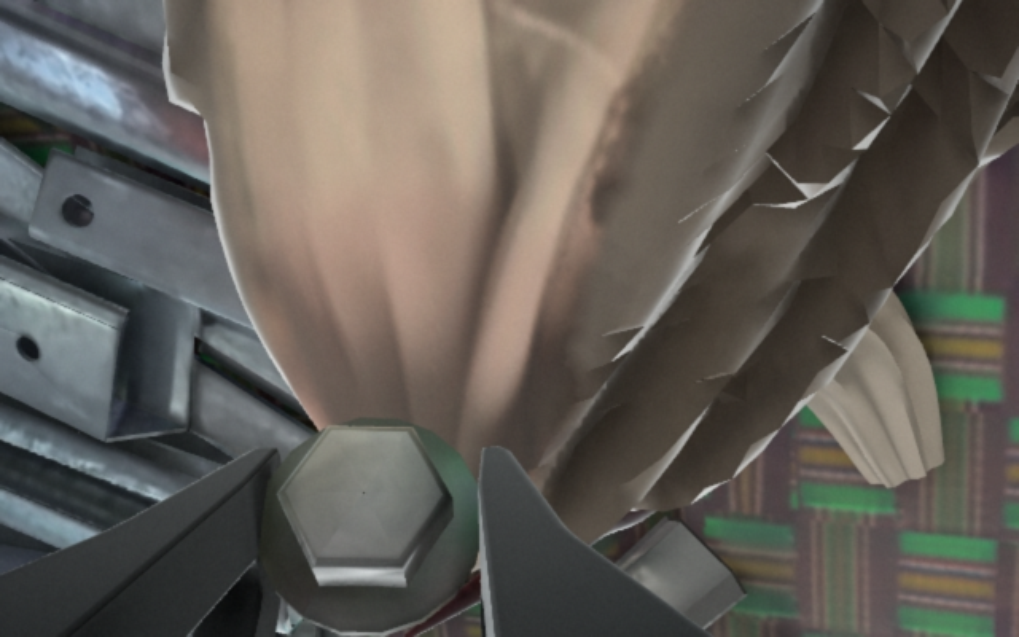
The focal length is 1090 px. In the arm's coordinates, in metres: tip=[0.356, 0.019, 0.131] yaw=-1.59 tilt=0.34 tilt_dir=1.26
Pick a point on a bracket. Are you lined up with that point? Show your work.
Bracket: pixel (166, 252)
Going straight down, the gripper lands at: (476, 384)
Error right in the picture ≈ -0.156 m
Error up in the picture ≈ -0.040 m (measured parallel to the ground, though from here the point appears above the landing spot)
Picture right, in the arm's axes = (cos(yaw), sin(yaw)) = (cos(-1.59), sin(-1.59)) = (-0.019, -1.000)
Picture up, in the arm's axes = (-sin(yaw), cos(yaw)) = (1.000, -0.019)
Move = error right · picture right + error up · picture up = -0.156 · (-0.019, -1.000) + (-0.040) · (1.000, -0.019) = (-0.037, 0.157) m
New position = tip + move = (0.356, 0.019) + (-0.037, 0.157) = (0.319, 0.176) m
Distance to move = √((-0.037)² + 0.157²) = 0.161 m
Lined up (within 0.02 m)? 0.161 ≥ 0.02, so no
